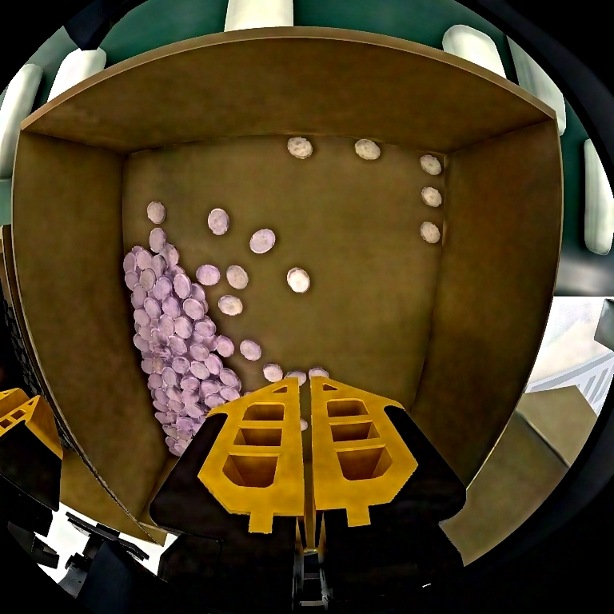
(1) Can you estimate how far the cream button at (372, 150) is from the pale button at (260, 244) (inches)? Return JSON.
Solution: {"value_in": 2.7}
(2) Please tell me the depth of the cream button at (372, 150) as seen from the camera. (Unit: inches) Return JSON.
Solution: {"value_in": 4.0}
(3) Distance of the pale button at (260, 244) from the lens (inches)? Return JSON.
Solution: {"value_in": 4.5}
